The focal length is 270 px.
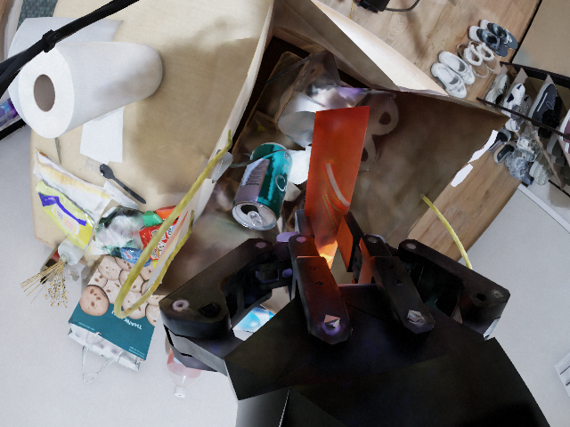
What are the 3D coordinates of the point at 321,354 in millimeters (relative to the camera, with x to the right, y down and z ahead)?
(10, 38, 66)

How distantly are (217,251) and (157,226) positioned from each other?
0.361m

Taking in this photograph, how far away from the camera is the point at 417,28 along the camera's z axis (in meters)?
1.012

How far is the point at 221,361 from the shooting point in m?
0.071

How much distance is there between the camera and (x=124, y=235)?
2.015 ft

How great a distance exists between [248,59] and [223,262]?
0.472m

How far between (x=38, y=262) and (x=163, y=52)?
2.479 feet

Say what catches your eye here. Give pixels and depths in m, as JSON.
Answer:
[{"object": "crumpled silver packaging", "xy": [329, 90], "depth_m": 0.366}, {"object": "white shoe", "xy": [469, 72], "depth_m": 1.056}]

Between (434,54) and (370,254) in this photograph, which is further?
(434,54)

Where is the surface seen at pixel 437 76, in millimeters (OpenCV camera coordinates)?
(755, -676, 1097)

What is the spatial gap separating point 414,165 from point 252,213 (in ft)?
0.605

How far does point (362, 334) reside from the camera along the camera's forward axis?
73 millimetres

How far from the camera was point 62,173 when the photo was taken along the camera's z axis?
534mm

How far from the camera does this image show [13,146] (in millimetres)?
866

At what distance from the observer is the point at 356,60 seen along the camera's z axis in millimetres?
171

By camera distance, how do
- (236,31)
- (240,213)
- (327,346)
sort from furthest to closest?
1. (236,31)
2. (240,213)
3. (327,346)

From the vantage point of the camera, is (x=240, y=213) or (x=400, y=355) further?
(x=240, y=213)

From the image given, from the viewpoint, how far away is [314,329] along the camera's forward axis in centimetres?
6.8
